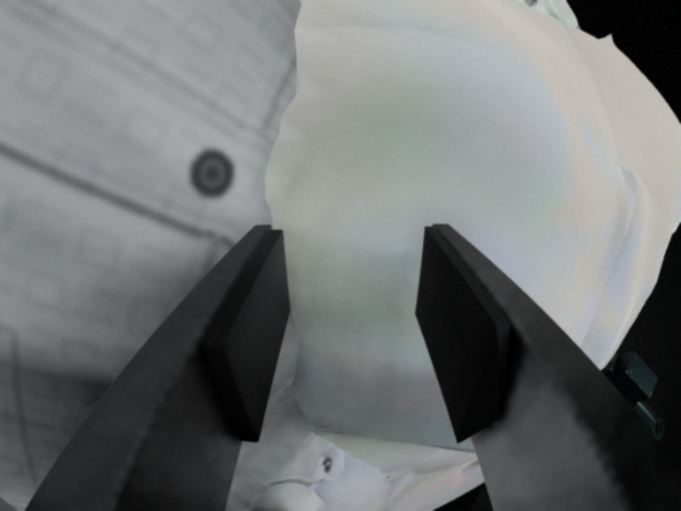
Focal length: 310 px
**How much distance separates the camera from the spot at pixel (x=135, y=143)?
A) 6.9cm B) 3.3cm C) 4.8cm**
A

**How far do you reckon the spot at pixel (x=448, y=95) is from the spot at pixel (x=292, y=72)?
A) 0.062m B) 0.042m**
A

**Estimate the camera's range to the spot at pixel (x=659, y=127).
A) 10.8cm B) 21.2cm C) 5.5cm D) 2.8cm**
A

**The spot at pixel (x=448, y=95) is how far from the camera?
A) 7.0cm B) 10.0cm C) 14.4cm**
A

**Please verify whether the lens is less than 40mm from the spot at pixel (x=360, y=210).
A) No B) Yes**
A

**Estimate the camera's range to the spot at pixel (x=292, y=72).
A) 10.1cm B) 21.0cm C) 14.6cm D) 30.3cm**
A

